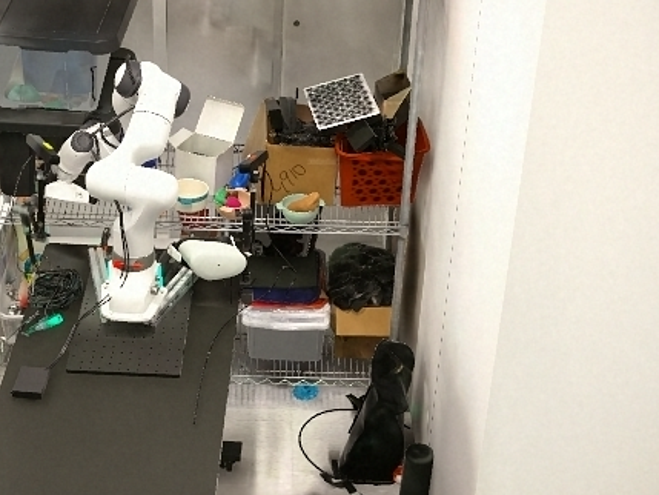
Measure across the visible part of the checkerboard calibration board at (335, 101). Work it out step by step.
Physical span ~ 20.0 cm
Edge pixels: (310, 109), (371, 92)
Span in the image = sqrt((371 - 310)**2 + (109 - 92)**2) = 63 px
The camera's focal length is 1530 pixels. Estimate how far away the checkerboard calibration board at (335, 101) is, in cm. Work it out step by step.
Distance from the camera = focal length * physical span / span in the image = 1530 * 20.0 / 63 = 485.7 cm
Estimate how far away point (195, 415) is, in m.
3.943
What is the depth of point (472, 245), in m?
4.014
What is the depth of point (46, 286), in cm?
437.2
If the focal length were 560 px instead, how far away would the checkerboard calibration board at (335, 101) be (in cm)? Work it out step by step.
Distance from the camera = focal length * physical span / span in the image = 560 * 20.0 / 63 = 177.8 cm
